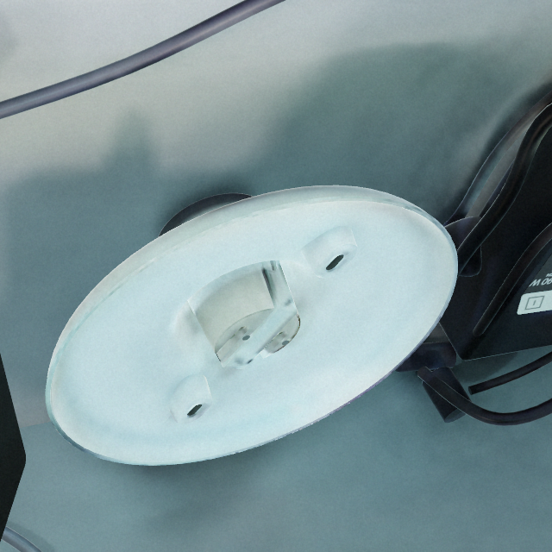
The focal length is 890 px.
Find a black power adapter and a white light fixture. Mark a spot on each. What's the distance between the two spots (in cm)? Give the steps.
Black power adapter: at (538, 247), depth ≈ 34.1 cm
White light fixture: at (362, 279), depth ≈ 31.1 cm
Gap in the image plane ≈ 7.1 cm
Depth gap = 34.1 - 31.1 = 3.0 cm
Distance = √(gap in the image plane² + depth gap²) = √(7.1² + 3.0²) = 7.7 cm
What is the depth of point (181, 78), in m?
0.265
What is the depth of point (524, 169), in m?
0.306
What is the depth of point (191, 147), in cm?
28.9
